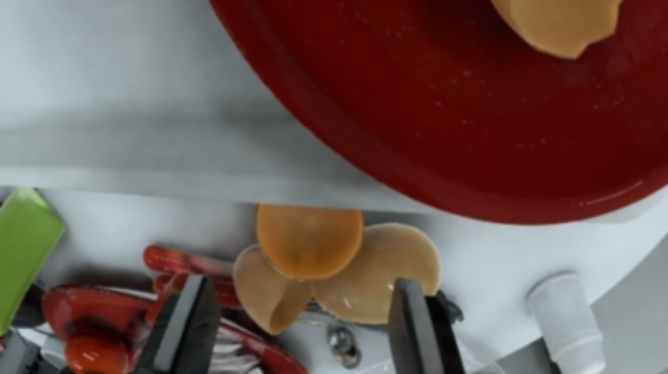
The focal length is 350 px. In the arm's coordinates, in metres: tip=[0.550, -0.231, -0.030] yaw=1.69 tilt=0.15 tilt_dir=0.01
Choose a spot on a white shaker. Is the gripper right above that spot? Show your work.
White shaker: pixel (582, 337)
Where the gripper would land: (310, 187)
Error right in the image ~ 0.164 m
Error up in the image ~ -0.075 m
Image right, in the arm's axes = (cos(yaw), sin(yaw)) = (cos(1.69), sin(1.69)) = (-0.119, 0.993)
Image up, in the arm's axes = (-sin(yaw), cos(yaw)) = (-0.993, -0.119)
Move = error right * image right + error up * image up = 0.164 * (-0.119, 0.993) + (-0.075) * (-0.993, -0.119) = (0.055, 0.172) m
Target = tip + move = (0.550, -0.231) + (0.055, 0.172) = (0.605, -0.059) m
Distance to move = sqrt(0.055**2 + 0.172**2) = 0.181 m
Lined up (within 0.02 m)? 0.181 >= 0.02, so no
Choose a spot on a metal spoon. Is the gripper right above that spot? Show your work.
Metal spoon: pixel (344, 341)
Where the gripper would land: (310, 187)
Error right in the image ~ 0.019 m
Error up in the image ~ -0.141 m
Image right, in the arm's axes = (cos(yaw), sin(yaw)) = (cos(1.69), sin(1.69)) = (-0.119, 0.993)
Image up, in the arm's axes = (-sin(yaw), cos(yaw)) = (-0.993, -0.119)
Move = error right * image right + error up * image up = 0.019 * (-0.119, 0.993) + (-0.141) * (-0.993, -0.119) = (0.138, 0.036) m
Target = tip + move = (0.550, -0.231) + (0.138, 0.036) = (0.688, -0.195) m
Distance to move = sqrt(0.138**2 + 0.036**2) = 0.143 m
Lined up (within 0.02 m)? 0.143 >= 0.02, so no
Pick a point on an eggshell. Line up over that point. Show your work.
Eggshell: pixel (565, 9)
Where the gripper would land: (310, 187)
Error right in the image ~ 0.080 m
Error up in the image ~ 0.089 m
Image right, in the arm's axes = (cos(yaw), sin(yaw)) = (cos(1.69), sin(1.69)) = (-0.119, 0.993)
Image up, in the arm's axes = (-sin(yaw), cos(yaw)) = (-0.993, -0.119)
Move = error right * image right + error up * image up = 0.080 * (-0.119, 0.993) + 0.089 * (-0.993, -0.119) = (-0.098, 0.069) m
Target = tip + move = (0.550, -0.231) + (-0.098, 0.069) = (0.452, -0.162) m
Distance to move = sqrt((-0.098)**2 + 0.069**2) = 0.120 m
Lined up before moving (within 0.02 m)? 0.120 >= 0.02, so no
